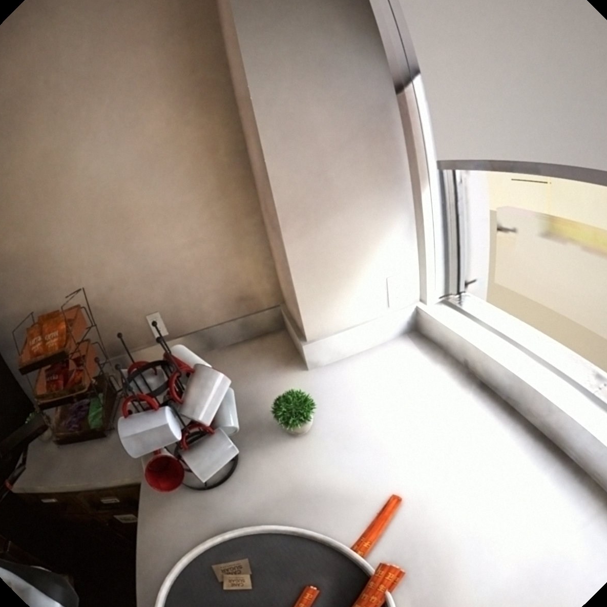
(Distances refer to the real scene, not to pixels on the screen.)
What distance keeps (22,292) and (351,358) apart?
4.798ft

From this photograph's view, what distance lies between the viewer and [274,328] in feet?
4.074

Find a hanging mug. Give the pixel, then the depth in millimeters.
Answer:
(139,430), 425 millimeters

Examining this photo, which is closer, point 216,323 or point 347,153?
point 347,153

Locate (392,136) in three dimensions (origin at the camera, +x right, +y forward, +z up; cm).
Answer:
(27.2, 74.0, 51.3)

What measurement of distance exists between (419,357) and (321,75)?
928 mm

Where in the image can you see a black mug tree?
(152, 364)

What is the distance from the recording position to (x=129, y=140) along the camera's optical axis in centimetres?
79.8

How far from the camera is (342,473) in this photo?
580 millimetres

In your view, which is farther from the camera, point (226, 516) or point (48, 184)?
point (48, 184)

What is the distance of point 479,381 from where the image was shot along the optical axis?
0.713 m

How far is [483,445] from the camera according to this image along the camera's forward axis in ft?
1.739

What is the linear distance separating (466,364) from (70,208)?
1.537 metres

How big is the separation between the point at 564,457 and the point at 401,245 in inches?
31.60

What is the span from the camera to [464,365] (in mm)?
783

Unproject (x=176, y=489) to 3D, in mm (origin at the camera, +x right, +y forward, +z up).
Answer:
(-336, 585, -492)

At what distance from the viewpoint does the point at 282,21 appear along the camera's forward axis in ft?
1.695

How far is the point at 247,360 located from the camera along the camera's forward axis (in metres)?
1.076

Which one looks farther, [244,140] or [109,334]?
[109,334]
